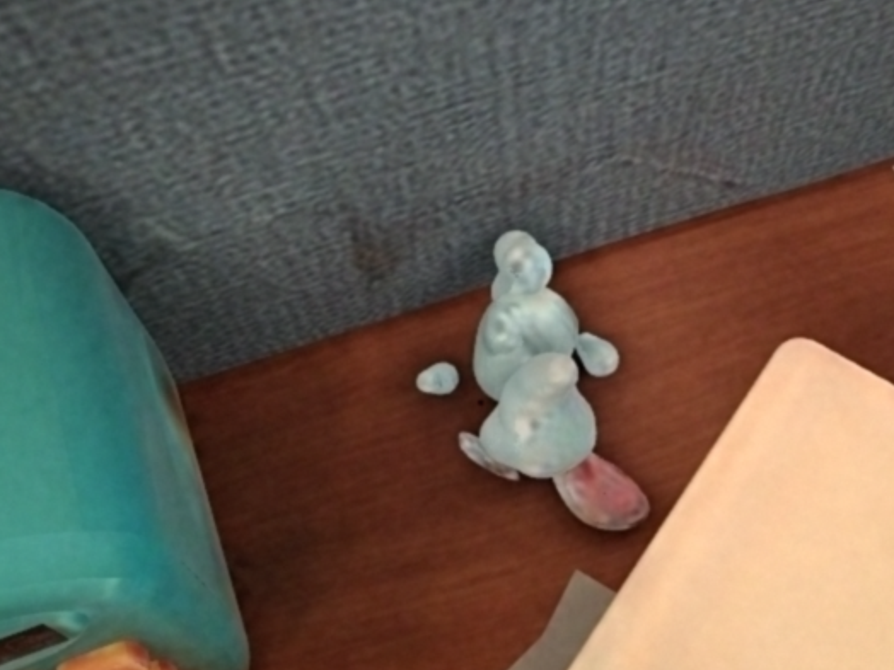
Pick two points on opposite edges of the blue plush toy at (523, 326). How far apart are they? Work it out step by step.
Real size ≈ 8.6 cm
Edge pixels: (504, 233), (557, 492)
Size in pixels = sqrt((557 - 504)^2 + (492 - 233)^2) = 264 px
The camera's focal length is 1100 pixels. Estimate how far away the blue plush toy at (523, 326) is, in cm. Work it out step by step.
Distance = focal length * real size / size in pixels = 1100 * 8.6 / 264 = 35.8 cm
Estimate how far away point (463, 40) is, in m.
0.290
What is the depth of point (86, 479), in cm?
22.8
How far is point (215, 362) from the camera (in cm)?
38.9
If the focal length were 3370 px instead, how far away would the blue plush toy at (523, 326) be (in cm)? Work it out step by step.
Distance = focal length * real size / size in pixels = 3370 * 8.6 / 264 = 109.8 cm
